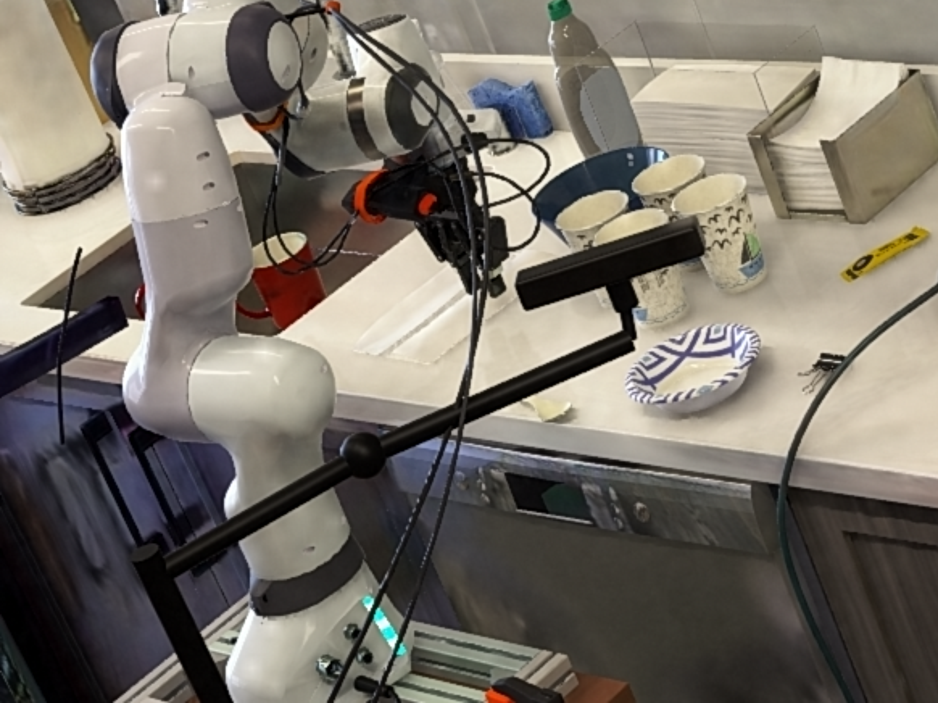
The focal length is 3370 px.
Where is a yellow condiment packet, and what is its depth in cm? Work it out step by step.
Position in the image: (913, 236)
Edges: (842, 277), (923, 229)
Size in the image = sqrt((923 - 842)^2 + (277 - 229)^2) = 94 px
Physical size ≈ 10.7 cm
Depth = focal length * physical size / size in the image = 3370 * 10.7 / 94 = 383.6 cm
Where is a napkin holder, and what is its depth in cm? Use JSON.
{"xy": [864, 181], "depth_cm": 378.6}
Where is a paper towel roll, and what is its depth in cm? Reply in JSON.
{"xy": [60, 107], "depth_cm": 473.1}
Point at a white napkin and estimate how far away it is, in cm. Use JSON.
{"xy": [431, 308], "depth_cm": 400.1}
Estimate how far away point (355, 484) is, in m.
4.043
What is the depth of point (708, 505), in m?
3.507
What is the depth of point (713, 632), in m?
3.638
